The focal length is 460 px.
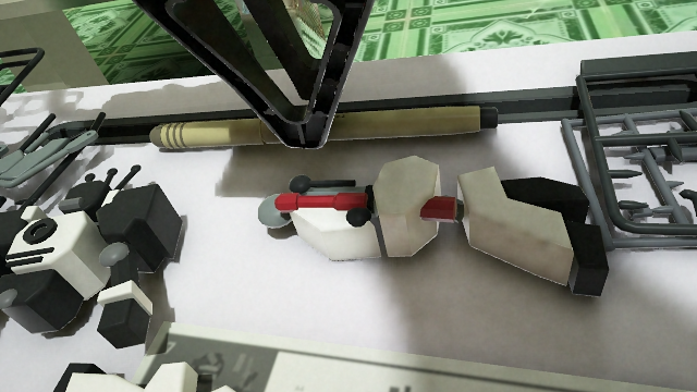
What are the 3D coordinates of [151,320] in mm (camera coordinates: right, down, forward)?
(-56, 35, 132)

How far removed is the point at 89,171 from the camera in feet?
0.63

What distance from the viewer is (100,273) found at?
137 mm

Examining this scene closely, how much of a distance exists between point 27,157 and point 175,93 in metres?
0.07

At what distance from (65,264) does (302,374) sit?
0.241 ft

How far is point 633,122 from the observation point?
0.14m

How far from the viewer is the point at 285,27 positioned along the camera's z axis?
15.3 centimetres

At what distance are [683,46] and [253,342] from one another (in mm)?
184

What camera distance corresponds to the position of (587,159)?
142mm

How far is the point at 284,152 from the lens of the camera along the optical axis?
6.89 inches

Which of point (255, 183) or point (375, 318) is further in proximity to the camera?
point (255, 183)

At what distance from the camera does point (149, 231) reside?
134 millimetres

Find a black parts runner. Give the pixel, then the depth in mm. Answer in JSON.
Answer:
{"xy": [682, 68], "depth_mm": 152}

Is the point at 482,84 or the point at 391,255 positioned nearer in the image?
the point at 391,255

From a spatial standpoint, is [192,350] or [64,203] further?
[64,203]

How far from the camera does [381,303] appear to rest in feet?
0.40

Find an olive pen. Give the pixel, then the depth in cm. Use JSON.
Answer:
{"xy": [357, 124], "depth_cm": 16.4}

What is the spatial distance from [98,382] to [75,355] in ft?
0.12

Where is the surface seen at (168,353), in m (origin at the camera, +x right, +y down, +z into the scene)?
(-0.047, 0.041, 0.120)
